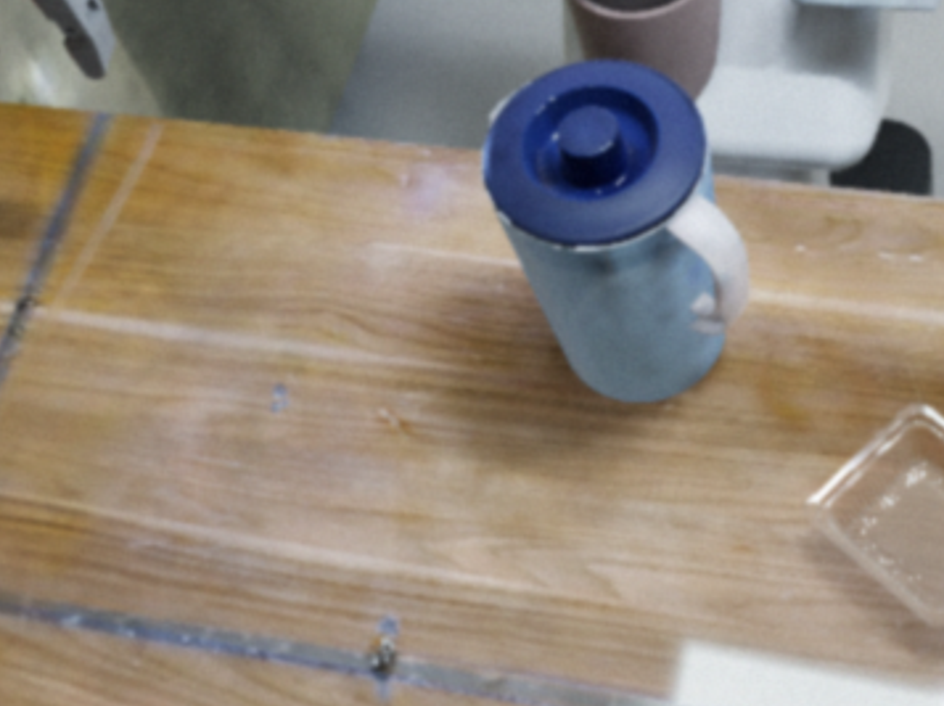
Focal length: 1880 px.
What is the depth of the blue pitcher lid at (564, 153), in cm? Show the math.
Real span ≈ 15.8 cm
Endpoints: (484, 153), (706, 153)
Span in pixels = 706 − 484 = 222 px
Depth = focal length × real span / span in pixels = 1880 × 15.8 / 222 = 133.8 cm
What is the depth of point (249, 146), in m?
1.736
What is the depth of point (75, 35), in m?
1.465
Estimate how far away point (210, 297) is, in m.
1.649
